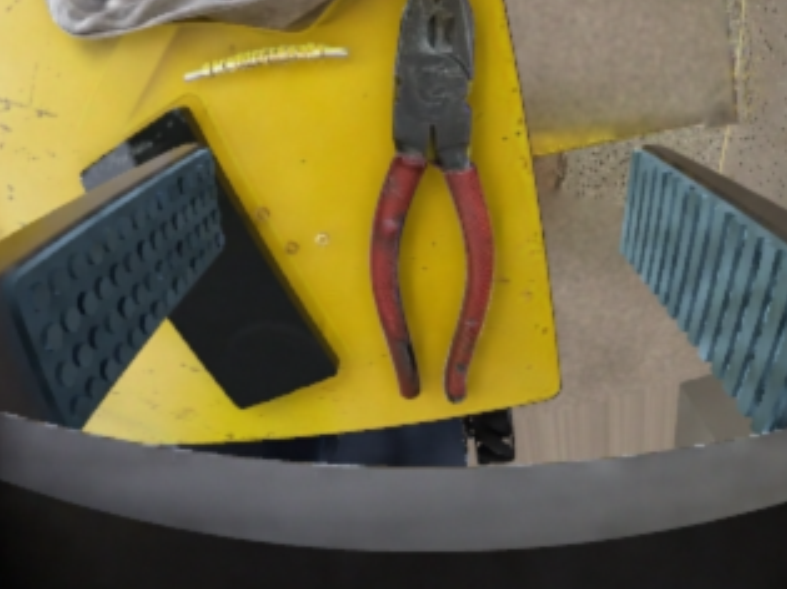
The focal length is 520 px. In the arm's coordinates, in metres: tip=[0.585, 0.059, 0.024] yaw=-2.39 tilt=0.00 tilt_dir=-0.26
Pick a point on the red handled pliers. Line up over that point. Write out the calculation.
Red handled pliers: at (420, 123)
Where the gripper would land: (425, 115)
Error right in the image ≈ -0.001 m
Error up in the image ≈ -0.003 m
Image right, in the arm's axes = (cos(yaw), sin(yaw)) = (cos(-2.39), sin(-2.39)) = (-0.731, -0.683)
Image up, in the arm's axes = (-sin(yaw), cos(yaw)) = (0.683, -0.731)
Move = error right × image right + error up × image up = -0.001 × (-0.731, -0.683) + (-0.003) × (0.683, -0.731) = (-0.001, 0.003) m
Goal = tip + move = (0.585, 0.059) + (-0.001, 0.003) = (0.584, 0.062) m
Length of the move = √((-0.001)² + 0.003²) = 0.003 m
Lined up already (within 0.02 m)? 0.003 < 0.02, so yes
